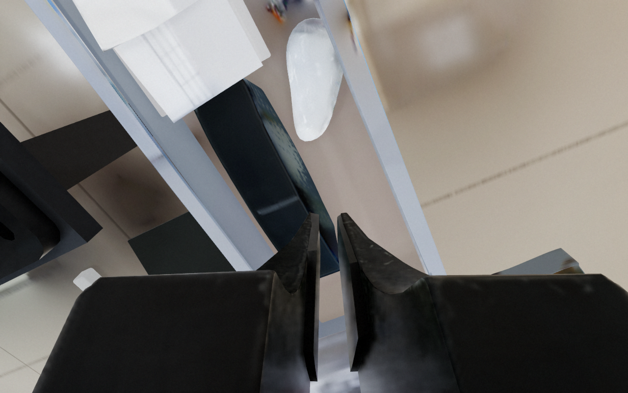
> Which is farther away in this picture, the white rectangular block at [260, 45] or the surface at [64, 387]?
white rectangular block at [260, 45]
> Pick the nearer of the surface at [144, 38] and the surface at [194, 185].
surface at [144, 38]
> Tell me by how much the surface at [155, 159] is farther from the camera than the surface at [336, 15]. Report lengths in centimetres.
3.0
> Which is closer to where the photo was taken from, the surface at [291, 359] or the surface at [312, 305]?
surface at [291, 359]
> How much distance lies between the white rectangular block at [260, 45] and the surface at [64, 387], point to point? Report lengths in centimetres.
16.0
